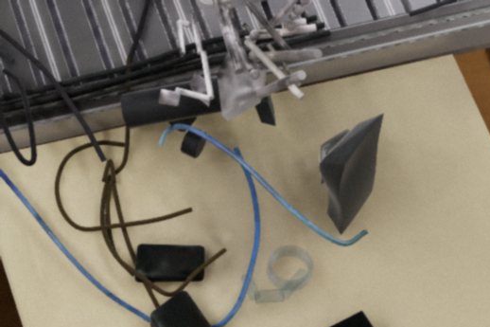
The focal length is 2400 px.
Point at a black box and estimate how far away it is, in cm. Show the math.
Location: (180, 267)
Endpoints: (136, 262), (201, 264)
Size in pixels = sqrt((201 - 136)^2 + (264 - 262)^2) = 65 px
True size: about 7.1 cm
Depth = focal length * true size / size in pixels = 2400 * 7.1 / 65 = 262.2 cm
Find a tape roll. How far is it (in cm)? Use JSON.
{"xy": [261, 297], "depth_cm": 260.9}
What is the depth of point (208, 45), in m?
2.805
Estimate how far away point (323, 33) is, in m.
2.801
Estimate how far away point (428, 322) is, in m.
2.625
